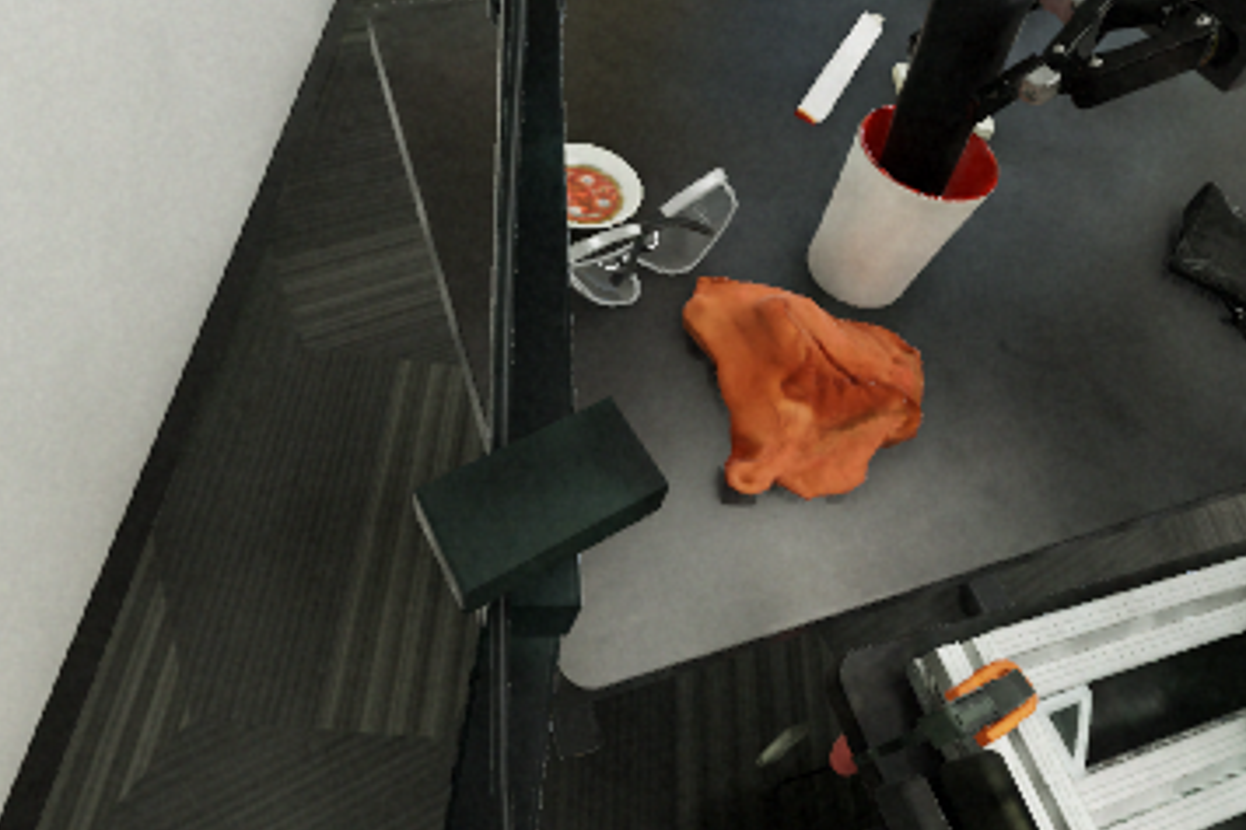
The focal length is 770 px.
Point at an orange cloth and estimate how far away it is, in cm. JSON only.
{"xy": [803, 362], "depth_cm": 47.7}
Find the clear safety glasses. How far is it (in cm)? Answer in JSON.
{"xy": [694, 211], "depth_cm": 55.2}
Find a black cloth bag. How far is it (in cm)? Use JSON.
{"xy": [1226, 239], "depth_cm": 62.0}
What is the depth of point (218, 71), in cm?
127.5
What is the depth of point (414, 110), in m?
0.598
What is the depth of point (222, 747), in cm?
108.4
